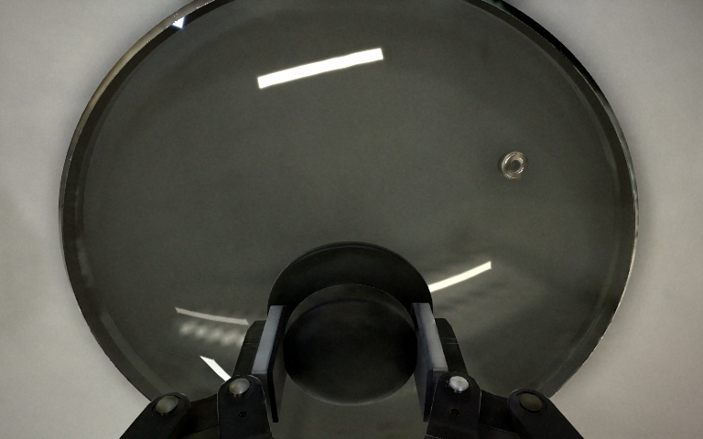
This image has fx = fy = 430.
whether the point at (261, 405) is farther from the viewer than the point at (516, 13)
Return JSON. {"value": false}
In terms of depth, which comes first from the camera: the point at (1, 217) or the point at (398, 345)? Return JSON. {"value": "point at (398, 345)"}
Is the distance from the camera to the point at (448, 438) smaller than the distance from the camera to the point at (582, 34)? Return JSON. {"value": true}
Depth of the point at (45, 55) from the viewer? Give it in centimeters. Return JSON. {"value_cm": 16.4}
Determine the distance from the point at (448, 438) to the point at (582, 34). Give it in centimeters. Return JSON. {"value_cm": 15.0}
